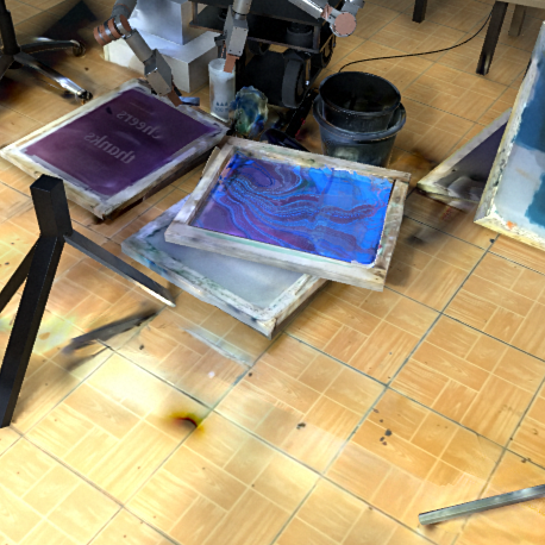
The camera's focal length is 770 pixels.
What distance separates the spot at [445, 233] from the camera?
232 centimeters
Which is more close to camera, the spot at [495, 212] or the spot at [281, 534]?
The spot at [281, 534]
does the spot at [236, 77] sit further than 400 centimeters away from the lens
Nope
